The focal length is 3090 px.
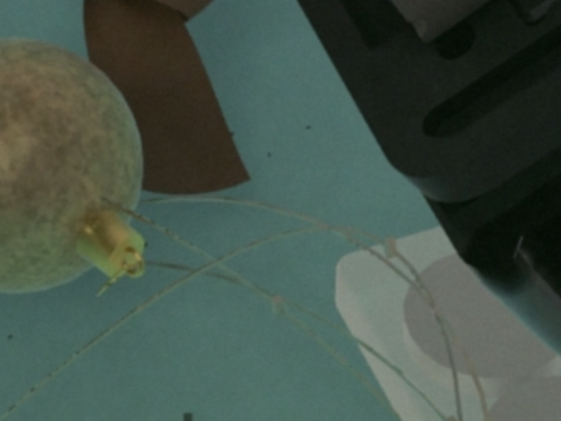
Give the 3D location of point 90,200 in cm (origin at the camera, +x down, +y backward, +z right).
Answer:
(-0.1, -45.6, -2.8)

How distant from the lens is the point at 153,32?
1.670 ft

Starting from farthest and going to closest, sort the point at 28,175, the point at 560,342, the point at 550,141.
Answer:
1. the point at 28,175
2. the point at 560,342
3. the point at 550,141

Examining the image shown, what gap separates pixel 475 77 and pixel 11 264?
23.2 centimetres

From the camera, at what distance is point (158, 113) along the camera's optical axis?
50.1 centimetres

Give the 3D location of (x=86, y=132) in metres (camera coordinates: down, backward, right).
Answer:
(-0.011, -0.455, -0.029)

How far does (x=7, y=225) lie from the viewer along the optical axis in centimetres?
45.3

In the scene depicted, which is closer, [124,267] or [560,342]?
[560,342]

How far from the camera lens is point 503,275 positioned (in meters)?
0.240

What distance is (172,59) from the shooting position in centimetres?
50.6

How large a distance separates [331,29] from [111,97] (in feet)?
0.730

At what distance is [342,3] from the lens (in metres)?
0.244

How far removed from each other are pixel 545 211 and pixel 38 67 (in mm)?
229

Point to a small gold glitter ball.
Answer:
(84,135)

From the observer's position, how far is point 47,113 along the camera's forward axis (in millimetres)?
453

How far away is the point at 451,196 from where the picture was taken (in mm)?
232

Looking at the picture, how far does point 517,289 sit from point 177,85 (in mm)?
266

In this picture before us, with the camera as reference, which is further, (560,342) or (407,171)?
(560,342)
